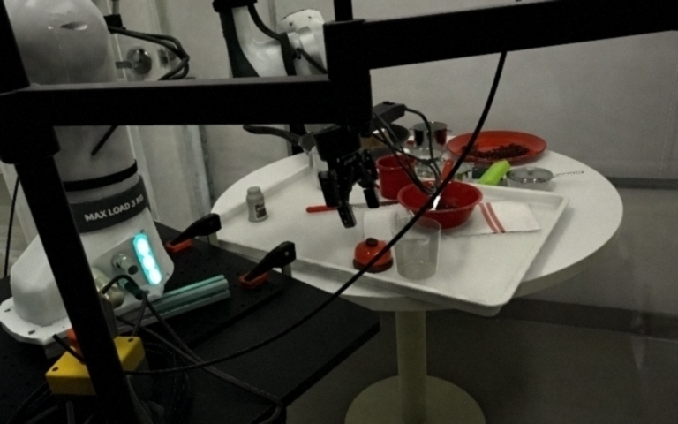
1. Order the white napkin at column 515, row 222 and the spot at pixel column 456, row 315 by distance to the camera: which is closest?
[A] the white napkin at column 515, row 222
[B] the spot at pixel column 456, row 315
[A] the white napkin at column 515, row 222
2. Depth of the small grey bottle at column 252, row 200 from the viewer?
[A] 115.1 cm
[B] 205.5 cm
[A] 115.1 cm
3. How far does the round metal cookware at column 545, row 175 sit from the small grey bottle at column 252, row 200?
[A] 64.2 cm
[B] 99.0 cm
[A] 64.2 cm
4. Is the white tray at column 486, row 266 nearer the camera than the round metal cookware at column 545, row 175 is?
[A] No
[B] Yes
[B] Yes
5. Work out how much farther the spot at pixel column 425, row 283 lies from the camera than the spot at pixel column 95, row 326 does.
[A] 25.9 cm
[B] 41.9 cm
[B] 41.9 cm
